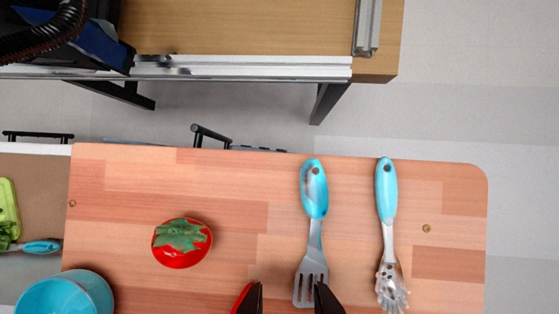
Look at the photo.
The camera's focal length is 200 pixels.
Operator: camera to the pasta spoon near (x=395, y=295) distance pls
I need it in meters.
Robot: 0.174 metres
Operator: camera to the spatula near (x=314, y=264) distance pls
I need it in meters.
Robot: 0.180 metres
Operator: camera to the utensil near (x=53, y=247) distance pls
I need it in meters.
Robot: 0.285 metres
Operator: camera to the black bar handle near (x=12, y=137) distance pls
I need it in meters.
Robot: 0.570 metres
